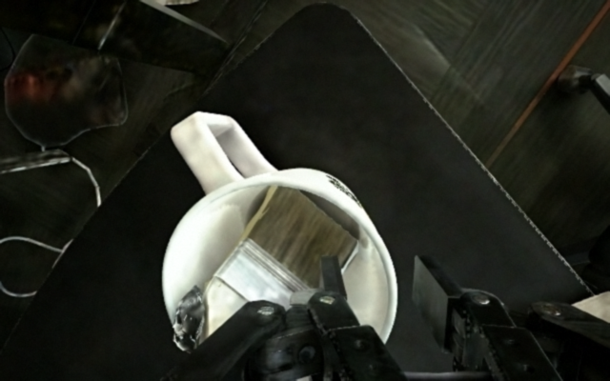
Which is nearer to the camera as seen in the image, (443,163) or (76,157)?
(443,163)

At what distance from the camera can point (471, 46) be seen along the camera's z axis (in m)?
0.845

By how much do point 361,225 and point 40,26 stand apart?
1.359 ft

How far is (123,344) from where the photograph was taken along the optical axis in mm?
276

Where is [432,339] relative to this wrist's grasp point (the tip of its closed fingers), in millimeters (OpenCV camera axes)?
(51, 58, 80)

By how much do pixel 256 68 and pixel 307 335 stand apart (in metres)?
0.161

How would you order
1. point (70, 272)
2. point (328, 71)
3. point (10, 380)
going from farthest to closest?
point (10, 380)
point (70, 272)
point (328, 71)

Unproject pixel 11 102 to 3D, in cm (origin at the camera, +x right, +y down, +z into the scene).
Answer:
(-70.0, -21.1, 93.3)

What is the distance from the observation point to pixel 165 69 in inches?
36.84

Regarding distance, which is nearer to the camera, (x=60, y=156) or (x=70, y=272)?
(x=70, y=272)

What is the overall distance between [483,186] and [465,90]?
72.5 centimetres

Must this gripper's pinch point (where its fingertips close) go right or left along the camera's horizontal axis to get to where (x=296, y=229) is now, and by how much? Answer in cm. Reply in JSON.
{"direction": "left", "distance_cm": 3.4}

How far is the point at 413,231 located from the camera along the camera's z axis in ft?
0.767

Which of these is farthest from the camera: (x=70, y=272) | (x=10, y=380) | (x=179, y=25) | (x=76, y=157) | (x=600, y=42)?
(x=76, y=157)

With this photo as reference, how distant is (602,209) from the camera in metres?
0.884

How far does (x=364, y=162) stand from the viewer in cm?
22.8

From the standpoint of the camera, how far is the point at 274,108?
0.228m

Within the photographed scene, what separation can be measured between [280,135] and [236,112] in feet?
0.096

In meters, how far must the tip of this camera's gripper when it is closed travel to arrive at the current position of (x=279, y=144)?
0.101

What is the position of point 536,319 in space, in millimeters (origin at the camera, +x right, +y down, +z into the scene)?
(67, 38, 114)

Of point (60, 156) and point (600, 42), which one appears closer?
point (60, 156)

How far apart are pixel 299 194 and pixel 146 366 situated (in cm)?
17.3

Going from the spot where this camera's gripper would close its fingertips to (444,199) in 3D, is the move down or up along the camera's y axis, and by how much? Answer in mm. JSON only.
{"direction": "up", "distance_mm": 31}

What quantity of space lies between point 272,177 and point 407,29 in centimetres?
82.3

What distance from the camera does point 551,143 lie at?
86.8cm

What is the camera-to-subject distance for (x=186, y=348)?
15.2cm

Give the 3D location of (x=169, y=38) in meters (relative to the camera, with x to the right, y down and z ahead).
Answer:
(-0.210, -0.235, 0.605)
